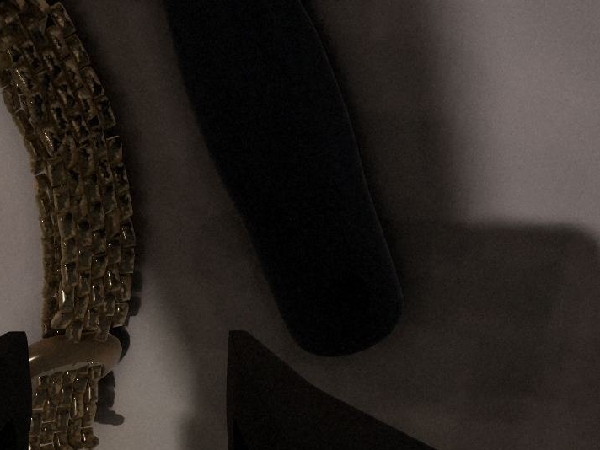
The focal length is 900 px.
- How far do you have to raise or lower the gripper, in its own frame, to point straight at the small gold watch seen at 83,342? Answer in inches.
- Down 1.2 inches.
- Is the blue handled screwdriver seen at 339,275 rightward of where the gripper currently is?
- Yep.
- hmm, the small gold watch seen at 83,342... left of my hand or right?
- Left.
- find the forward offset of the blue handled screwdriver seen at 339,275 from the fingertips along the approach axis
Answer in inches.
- 0.9 inches.
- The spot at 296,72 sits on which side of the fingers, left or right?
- Right.
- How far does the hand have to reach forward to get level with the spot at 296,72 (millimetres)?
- 27 millimetres.
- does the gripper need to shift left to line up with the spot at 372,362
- Nope.
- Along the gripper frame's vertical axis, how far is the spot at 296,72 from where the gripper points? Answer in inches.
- Up 1.5 inches.
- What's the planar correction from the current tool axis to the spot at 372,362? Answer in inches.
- Right 2.0 inches, down 1.2 inches.
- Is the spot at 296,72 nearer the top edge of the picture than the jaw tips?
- Yep.
